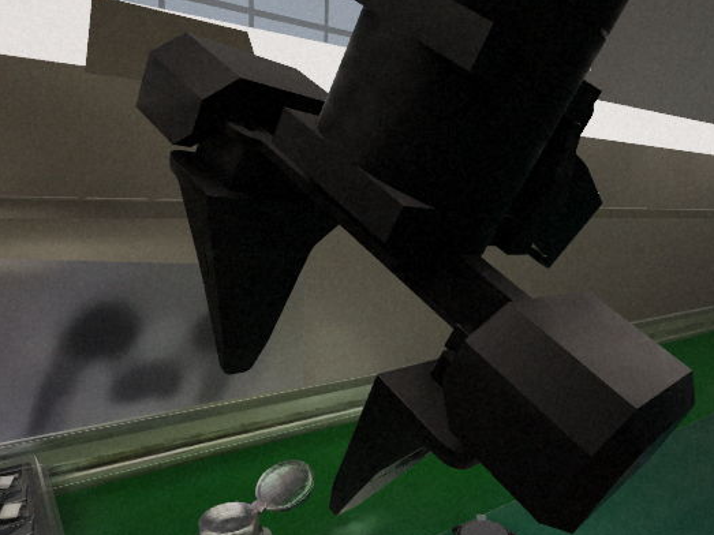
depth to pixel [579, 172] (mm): 173
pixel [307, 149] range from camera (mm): 149
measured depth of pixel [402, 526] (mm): 491
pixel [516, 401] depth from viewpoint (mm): 106
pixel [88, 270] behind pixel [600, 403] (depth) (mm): 511
